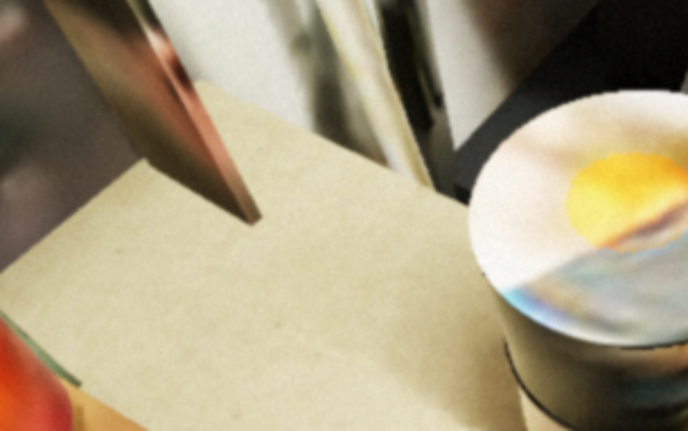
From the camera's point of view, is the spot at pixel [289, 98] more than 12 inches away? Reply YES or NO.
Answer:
YES
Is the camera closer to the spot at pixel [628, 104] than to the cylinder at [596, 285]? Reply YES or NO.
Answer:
NO
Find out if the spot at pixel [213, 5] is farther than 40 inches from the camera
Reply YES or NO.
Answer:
NO
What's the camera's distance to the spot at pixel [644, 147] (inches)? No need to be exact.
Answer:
9 inches
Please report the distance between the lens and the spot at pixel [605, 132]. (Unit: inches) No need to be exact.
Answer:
9 inches
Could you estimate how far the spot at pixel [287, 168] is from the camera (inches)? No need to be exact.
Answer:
18 inches
